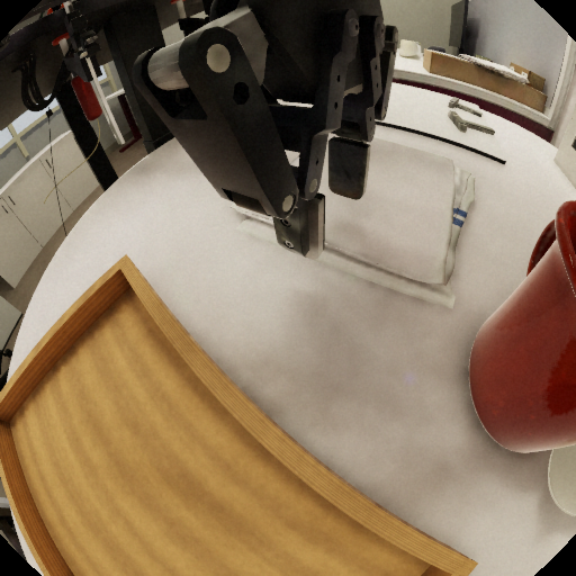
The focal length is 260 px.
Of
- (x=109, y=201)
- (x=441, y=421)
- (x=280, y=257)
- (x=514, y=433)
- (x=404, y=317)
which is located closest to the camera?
(x=514, y=433)

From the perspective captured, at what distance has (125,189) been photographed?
23.9cm

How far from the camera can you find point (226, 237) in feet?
0.56

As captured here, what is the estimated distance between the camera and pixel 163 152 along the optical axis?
11.06 inches

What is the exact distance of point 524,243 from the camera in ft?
0.47

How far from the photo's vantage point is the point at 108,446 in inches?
3.55

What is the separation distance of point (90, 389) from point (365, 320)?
0.505ft

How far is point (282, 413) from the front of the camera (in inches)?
4.13

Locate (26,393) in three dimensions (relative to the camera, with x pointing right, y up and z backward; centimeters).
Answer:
(-17.6, -7.1, -10.1)

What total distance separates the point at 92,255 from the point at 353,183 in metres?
0.21

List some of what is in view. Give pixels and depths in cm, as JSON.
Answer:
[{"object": "wooden tray wall", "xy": [171, 329], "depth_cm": 10.5}, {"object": "long box", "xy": [496, 79], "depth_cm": 44.4}]

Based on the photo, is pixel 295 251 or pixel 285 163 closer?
pixel 285 163

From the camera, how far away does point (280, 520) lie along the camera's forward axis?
7.2 centimetres

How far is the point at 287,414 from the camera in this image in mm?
105

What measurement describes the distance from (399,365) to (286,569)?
0.10 m

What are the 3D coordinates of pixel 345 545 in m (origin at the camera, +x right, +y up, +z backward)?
(0.022, -0.098, -0.063)

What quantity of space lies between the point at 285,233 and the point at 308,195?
25mm

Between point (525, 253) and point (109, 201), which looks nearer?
point (525, 253)
